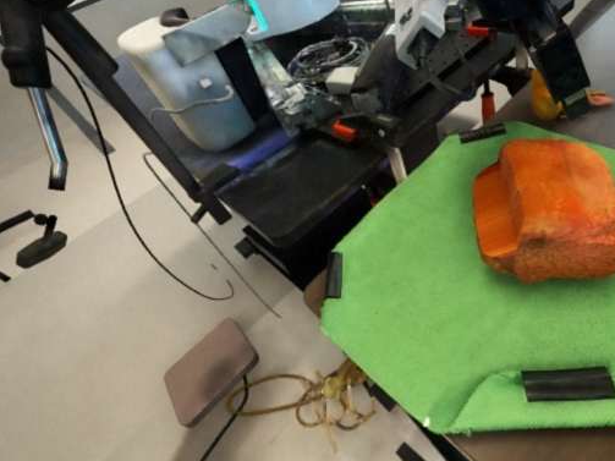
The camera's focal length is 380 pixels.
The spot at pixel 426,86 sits forty-six centimetres from the camera.
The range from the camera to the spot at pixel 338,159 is forty-four centimetres.
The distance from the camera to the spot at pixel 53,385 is one hundred forty-three centimetres.
